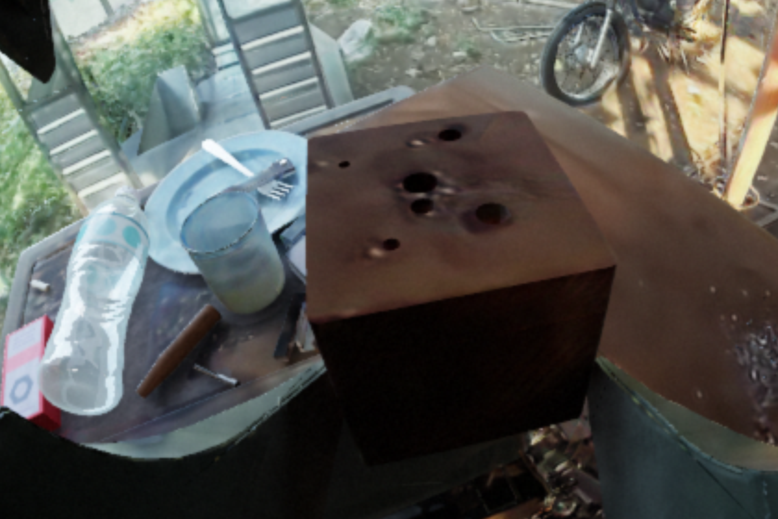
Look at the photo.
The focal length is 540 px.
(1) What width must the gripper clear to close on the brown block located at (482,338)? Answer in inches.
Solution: Approximately 2.5 in.
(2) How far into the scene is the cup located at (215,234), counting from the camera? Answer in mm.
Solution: Approximately 447 mm.
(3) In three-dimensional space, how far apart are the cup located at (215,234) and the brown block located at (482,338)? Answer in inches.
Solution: Approximately 15.7 in.
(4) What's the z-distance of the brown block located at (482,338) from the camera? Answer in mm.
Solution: Approximately 116 mm.
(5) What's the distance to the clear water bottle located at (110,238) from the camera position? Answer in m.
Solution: Approximately 0.431 m.
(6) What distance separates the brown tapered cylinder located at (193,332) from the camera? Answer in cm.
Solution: Approximately 42.4 cm.
